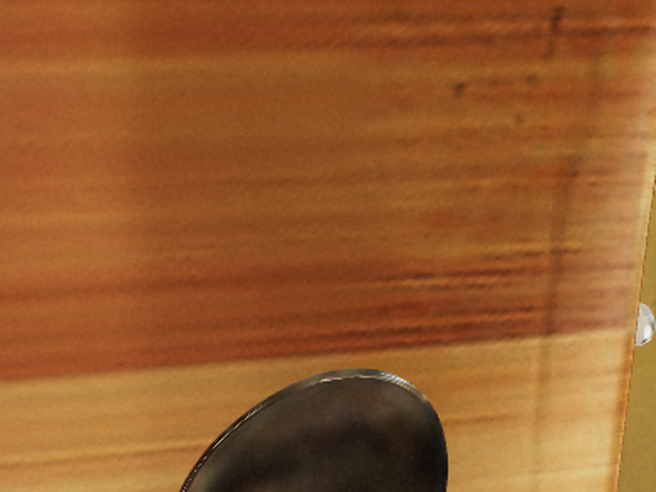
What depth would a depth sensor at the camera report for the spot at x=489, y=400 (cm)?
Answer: 21.3cm
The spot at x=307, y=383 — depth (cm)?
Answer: 11.7cm
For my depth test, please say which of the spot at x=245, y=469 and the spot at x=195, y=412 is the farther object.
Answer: the spot at x=195, y=412
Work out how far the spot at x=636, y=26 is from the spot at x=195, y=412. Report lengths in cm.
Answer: 8.5cm
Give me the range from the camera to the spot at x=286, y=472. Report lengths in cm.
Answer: 12.8cm
